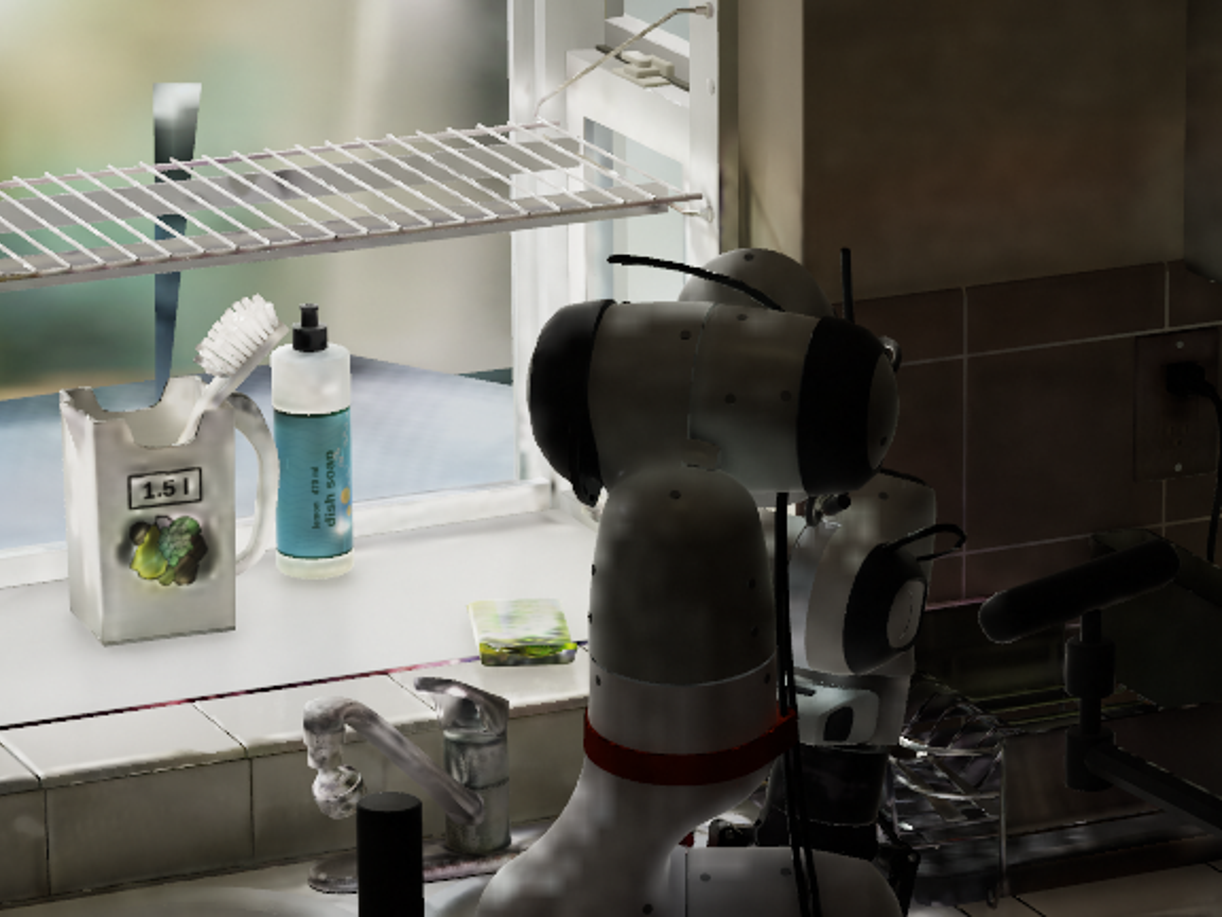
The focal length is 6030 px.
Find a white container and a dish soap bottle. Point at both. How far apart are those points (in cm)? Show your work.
White container: pixel (162, 518), depth ~ 450.2 cm
Dish soap bottle: pixel (306, 474), depth ~ 463.5 cm
Gap across the image ~ 11.0 cm
Depth gap = 463.5 - 450.2 = 13.3 cm
Straight-line distance = sqrt(gap across the image**2 + depth gap**2) = sqrt(11.0**2 + 13.3**2) = 17.3 cm
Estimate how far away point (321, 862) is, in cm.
428.9
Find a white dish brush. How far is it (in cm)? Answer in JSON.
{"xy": [251, 321], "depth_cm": 449.1}
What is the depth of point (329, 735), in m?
4.069
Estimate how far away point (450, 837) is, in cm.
431.0
